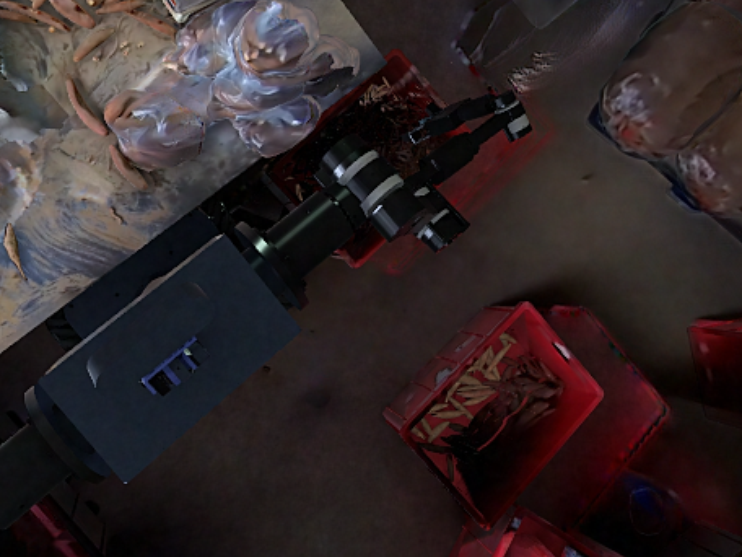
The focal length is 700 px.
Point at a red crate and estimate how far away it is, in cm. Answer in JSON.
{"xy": [493, 474], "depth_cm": 238.5}
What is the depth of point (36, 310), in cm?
147.6
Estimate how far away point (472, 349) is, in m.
2.336
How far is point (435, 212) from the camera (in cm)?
130.3
